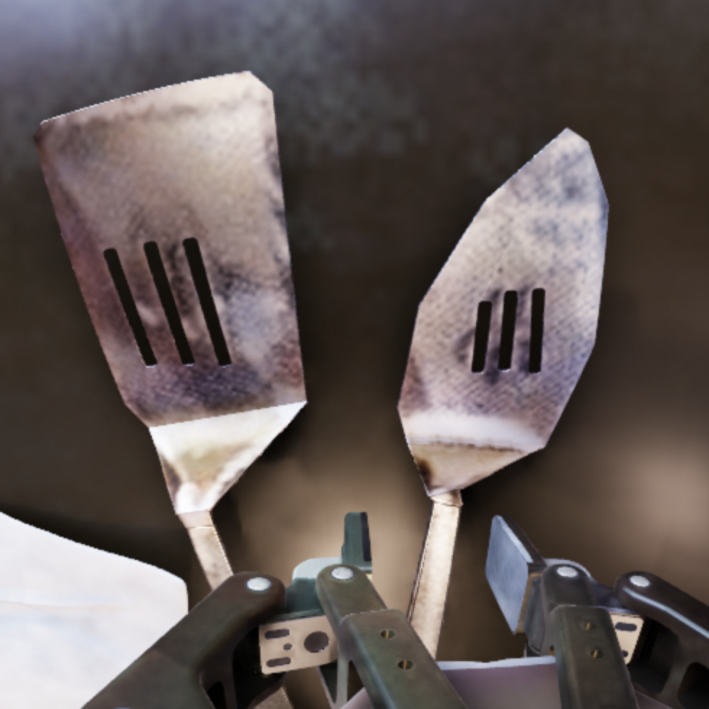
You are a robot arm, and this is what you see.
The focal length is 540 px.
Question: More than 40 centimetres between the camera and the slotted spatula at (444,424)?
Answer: no

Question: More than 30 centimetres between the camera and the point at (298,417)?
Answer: no

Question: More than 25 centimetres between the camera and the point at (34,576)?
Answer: no

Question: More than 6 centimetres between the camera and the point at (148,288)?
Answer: yes

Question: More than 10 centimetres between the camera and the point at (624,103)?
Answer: yes

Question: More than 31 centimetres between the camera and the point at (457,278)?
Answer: no

